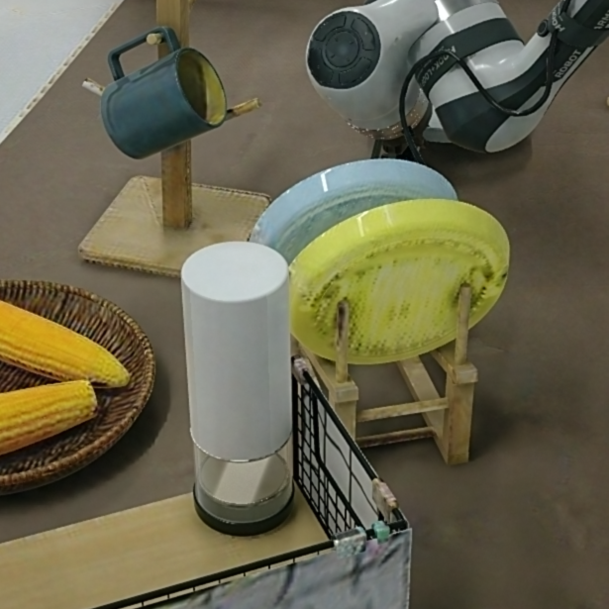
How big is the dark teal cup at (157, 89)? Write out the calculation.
Real size ≈ 11.6 cm
Edge pixels: (101, 114), (212, 66)
Size in the image = √((212 − 101)² + (114 − 66)²) = 121 px
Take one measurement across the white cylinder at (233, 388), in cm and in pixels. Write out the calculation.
Real size ≈ 6.1 cm
Edge pixels: (188, 390), (291, 387)
Size in the image = √((291 − 188)² + (390 − 387)²) = 103 px
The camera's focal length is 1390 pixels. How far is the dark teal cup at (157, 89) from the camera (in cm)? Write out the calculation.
Depth = focal length × real size ÷ size in the image = 1390 × 11.6 ÷ 121 = 133.3 cm
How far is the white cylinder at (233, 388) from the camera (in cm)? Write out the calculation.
Depth = focal length × real size ÷ size in the image = 1390 × 6.1 ÷ 103 = 82.3 cm
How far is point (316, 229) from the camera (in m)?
1.134
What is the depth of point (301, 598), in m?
0.735
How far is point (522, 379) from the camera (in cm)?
123.0
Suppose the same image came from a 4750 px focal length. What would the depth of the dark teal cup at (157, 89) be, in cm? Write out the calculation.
Depth = focal length × real size ÷ size in the image = 4750 × 11.6 ÷ 121 = 455.4 cm
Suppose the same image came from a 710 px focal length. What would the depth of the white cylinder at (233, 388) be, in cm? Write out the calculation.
Depth = focal length × real size ÷ size in the image = 710 × 6.1 ÷ 103 = 42.0 cm
